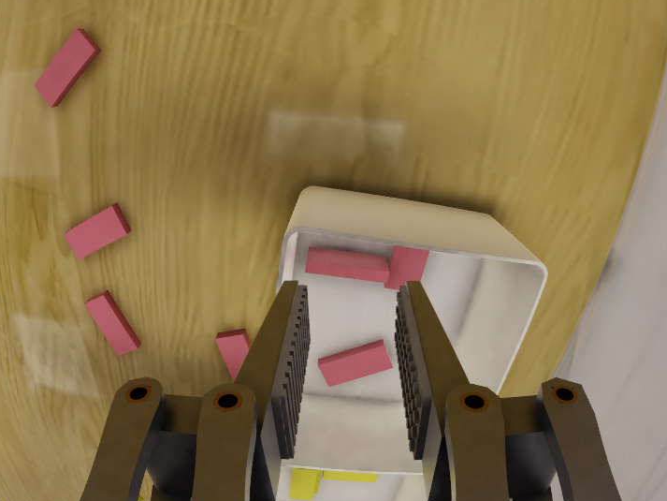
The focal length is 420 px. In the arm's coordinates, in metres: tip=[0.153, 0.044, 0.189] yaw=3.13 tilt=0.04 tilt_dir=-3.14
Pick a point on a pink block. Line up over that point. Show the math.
Pink block: at (49, 84)
Spot straight below the gripper: (345, 216)
Offset right in the image ≈ -0.173 m
Offset up in the image ≈ 0.092 m
Image right, in the arm's axes = (cos(yaw), sin(yaw)) = (cos(3.13), sin(3.13)) = (-1.000, 0.012)
Image up, in the arm's axes = (-sin(yaw), cos(yaw)) = (-0.012, -1.000)
Move = offset right × image right + offset up × image up = -0.173 × (-1.000, 0.012) + 0.092 × (-0.012, -1.000) = (0.172, -0.094) m
Goal = tip + move = (0.153, 0.044) + (0.172, -0.094) = (0.325, -0.050) m
Distance to move = √(0.172² + (-0.094)²) = 0.196 m
Lined up already (within 0.02 m)? 0.196 ≥ 0.02, so no
